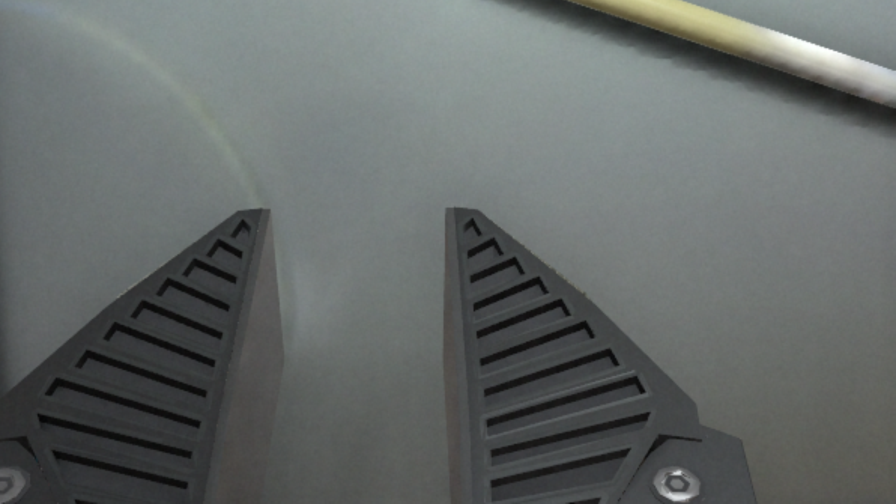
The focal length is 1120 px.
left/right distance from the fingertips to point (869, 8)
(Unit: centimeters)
right 8.6 centimeters

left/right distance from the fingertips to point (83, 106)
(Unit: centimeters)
left 4.8 centimeters

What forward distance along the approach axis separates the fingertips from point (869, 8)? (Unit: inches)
2.3 inches

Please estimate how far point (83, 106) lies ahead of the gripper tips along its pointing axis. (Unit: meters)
0.042 meters

